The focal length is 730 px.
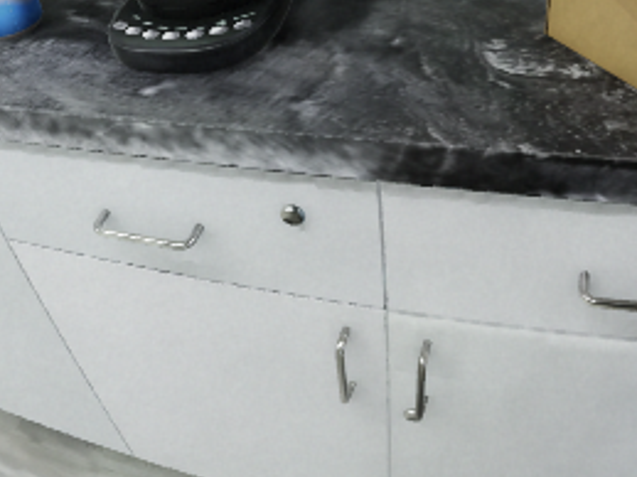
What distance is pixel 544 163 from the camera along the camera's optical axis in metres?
0.487

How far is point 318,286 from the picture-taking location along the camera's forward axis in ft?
2.214

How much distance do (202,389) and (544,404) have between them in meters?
0.422

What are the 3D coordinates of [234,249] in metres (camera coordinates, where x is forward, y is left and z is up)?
(0.670, 0.077, -0.010)

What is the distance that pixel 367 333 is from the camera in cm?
70.9

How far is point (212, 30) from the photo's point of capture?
0.591 meters

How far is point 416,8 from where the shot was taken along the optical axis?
629mm

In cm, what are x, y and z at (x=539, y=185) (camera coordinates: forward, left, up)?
(50.2, -15.8, 3.3)

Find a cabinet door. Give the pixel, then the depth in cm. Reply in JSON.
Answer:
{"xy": [498, 397], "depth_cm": 73.2}

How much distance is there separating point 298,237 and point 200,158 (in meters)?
0.114

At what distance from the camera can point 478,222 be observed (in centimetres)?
55.9

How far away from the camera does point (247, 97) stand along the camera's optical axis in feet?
1.862

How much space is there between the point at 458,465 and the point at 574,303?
35.2 centimetres

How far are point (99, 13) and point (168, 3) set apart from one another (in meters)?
0.151

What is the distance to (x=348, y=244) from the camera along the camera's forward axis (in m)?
0.620
